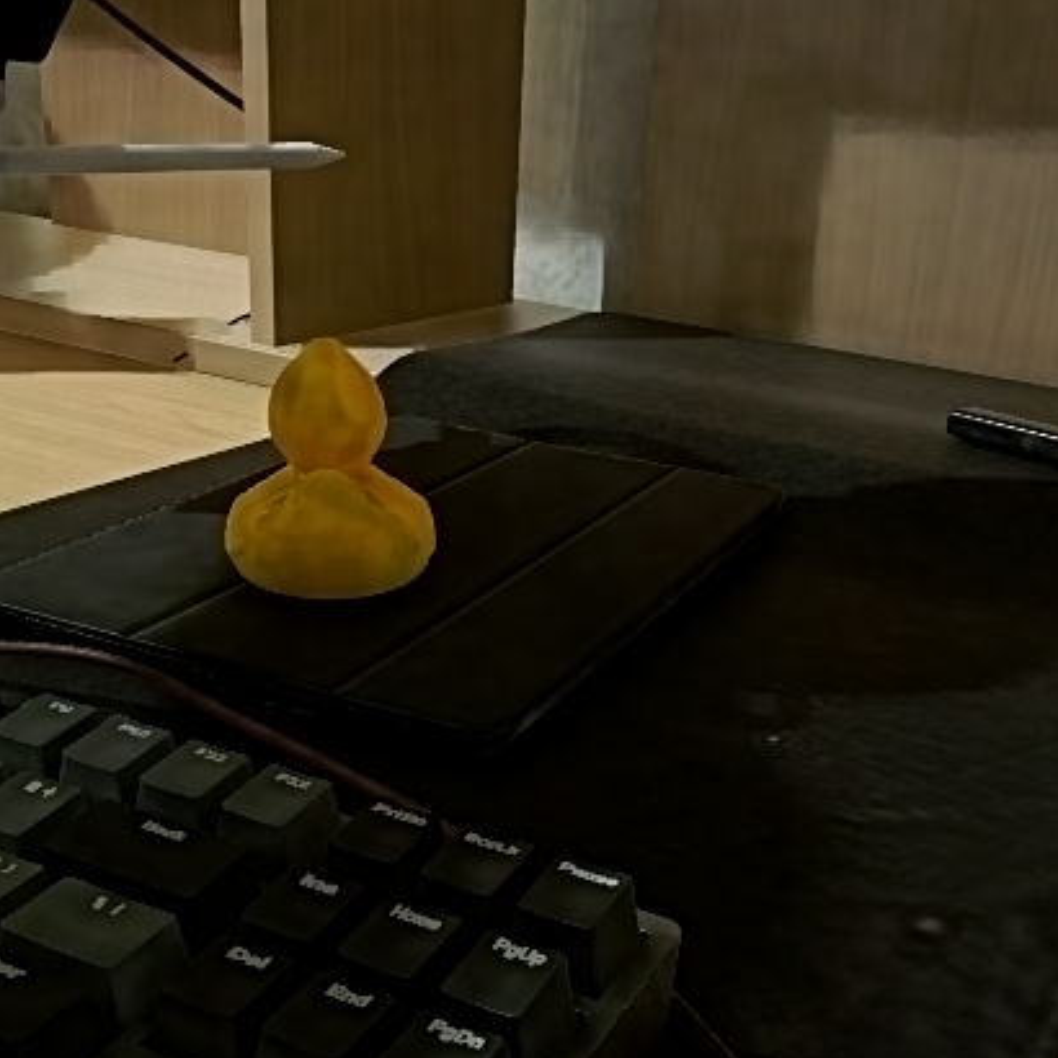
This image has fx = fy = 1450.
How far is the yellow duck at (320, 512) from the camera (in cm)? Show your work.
True size ~ 6.5 cm
Edges: (271, 394), (357, 598)
Size in the image = sqrt((357 - 271)**2 + (598 - 394)**2) = 221 px
Distance from the camera = focal length * true size / size in the image = 1450 * 6.5 / 221 = 42.6 cm
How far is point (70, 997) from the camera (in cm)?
22.0
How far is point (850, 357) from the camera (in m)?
0.790
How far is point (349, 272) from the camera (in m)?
0.774
